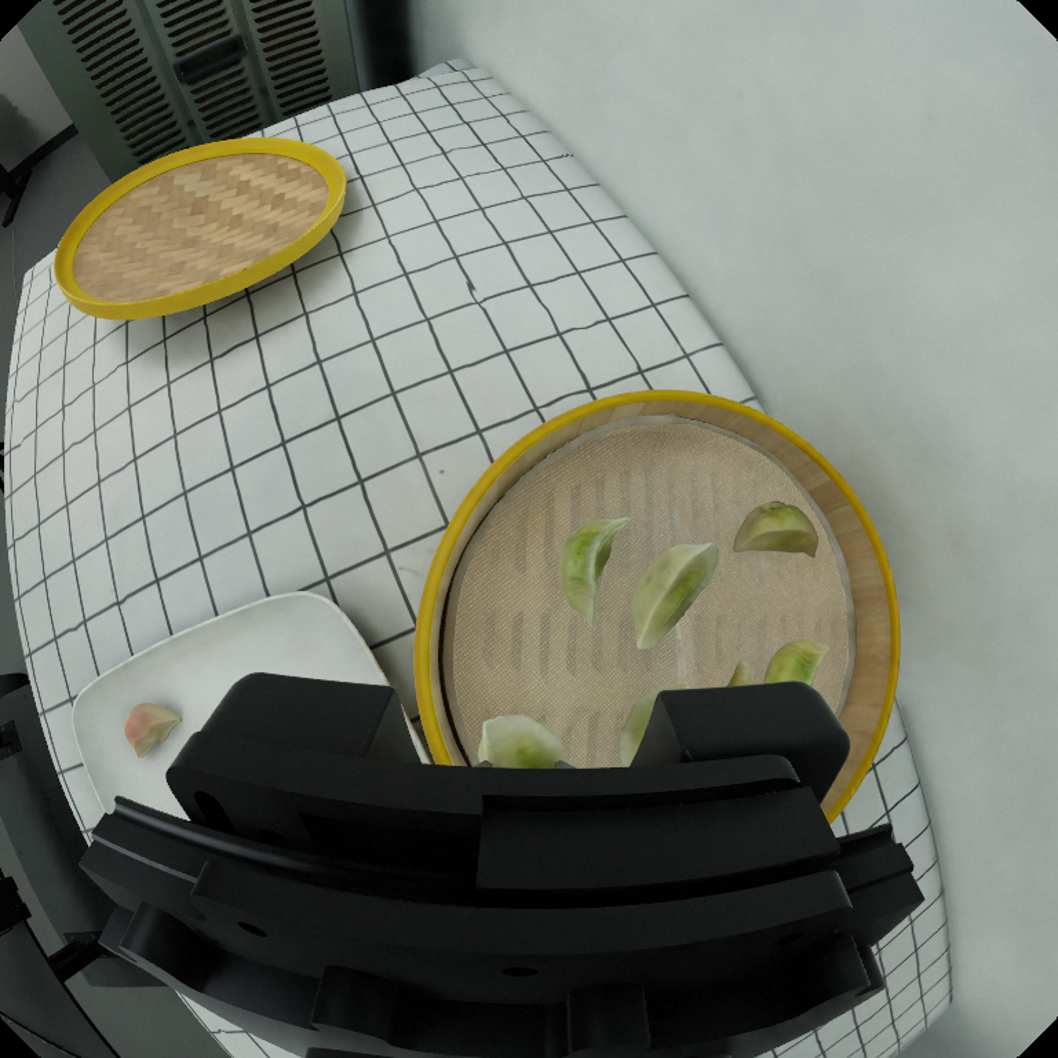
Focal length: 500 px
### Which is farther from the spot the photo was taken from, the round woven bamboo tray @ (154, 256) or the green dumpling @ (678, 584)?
The round woven bamboo tray is more distant.

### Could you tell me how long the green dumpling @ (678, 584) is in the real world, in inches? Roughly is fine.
About 2 inches, I think.

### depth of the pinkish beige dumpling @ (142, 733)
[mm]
The pinkish beige dumpling @ (142, 733) sits about 216 millimeters away.

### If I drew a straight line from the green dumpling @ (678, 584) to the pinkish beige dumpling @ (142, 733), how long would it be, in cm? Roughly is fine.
Estimated: 32 centimeters.

